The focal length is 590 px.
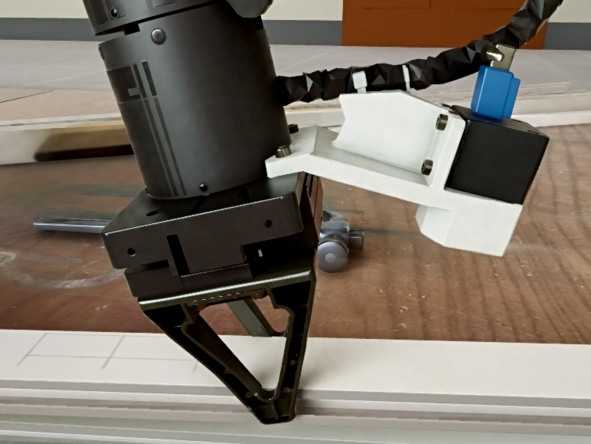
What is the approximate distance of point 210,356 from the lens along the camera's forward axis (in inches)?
8.87

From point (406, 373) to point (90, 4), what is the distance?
0.178 metres

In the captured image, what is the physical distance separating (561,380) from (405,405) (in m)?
0.063

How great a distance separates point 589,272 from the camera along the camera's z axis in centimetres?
45.9

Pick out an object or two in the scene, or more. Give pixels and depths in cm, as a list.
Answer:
- metal profile [576, 120]: 104.5 cm
- white profile [465, 384]: 23.5 cm

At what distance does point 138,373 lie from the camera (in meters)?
0.244

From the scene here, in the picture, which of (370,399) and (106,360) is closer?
(370,399)

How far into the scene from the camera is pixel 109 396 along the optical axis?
254 millimetres

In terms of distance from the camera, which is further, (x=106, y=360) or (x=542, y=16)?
(x=106, y=360)

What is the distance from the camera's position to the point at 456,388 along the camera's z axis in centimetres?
23.2

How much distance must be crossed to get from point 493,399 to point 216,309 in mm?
212

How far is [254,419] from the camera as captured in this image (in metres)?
0.239

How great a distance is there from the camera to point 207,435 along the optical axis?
0.248 metres

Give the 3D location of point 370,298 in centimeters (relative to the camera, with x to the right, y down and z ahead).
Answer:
(5.2, 5.4, 41.3)

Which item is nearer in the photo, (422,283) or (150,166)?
(150,166)

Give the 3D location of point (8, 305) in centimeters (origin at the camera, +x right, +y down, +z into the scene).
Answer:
(-19.6, 5.7, 39.7)

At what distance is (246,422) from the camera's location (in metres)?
0.240

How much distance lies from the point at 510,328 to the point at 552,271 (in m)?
0.108
